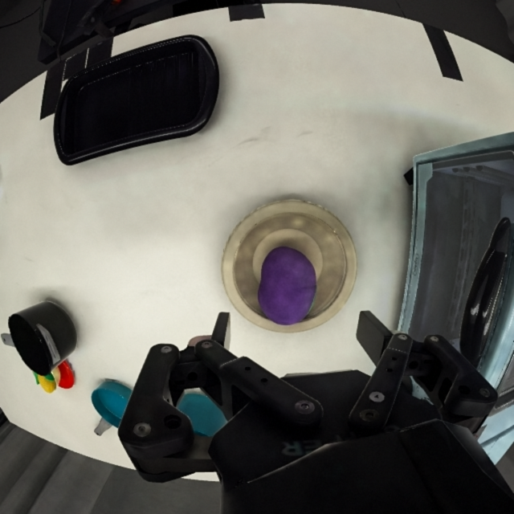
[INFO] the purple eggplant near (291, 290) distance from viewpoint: 0.255m
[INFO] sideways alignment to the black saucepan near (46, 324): Left: 0.346m
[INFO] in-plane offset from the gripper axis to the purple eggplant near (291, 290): Right: 0.012m / down: 0.011m
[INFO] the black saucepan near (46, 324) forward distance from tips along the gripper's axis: 0.107m
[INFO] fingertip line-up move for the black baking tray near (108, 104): Left: 0.236m / up: 0.232m
